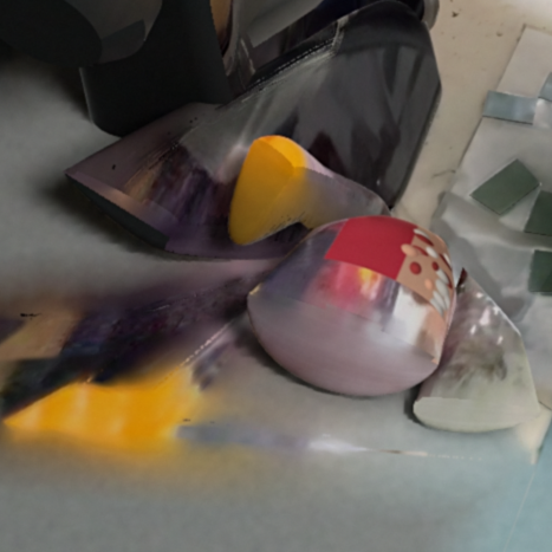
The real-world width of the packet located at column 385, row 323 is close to 0.11 m.
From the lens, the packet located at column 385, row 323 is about 1.42 m away.
